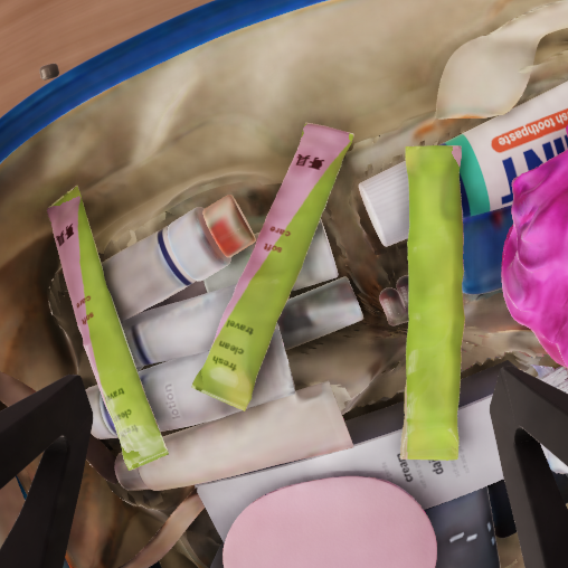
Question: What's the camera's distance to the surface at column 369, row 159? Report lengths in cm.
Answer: Approx. 25.2 cm

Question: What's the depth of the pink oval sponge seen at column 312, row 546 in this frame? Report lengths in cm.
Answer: Approx. 21.8 cm

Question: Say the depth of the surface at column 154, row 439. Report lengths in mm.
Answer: Approx. 205 mm

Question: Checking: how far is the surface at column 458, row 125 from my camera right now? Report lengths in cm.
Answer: Approx. 24.3 cm

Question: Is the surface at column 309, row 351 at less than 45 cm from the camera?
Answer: Yes

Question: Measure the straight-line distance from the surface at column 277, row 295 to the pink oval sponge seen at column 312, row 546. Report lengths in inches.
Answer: Approx. 4.8 in

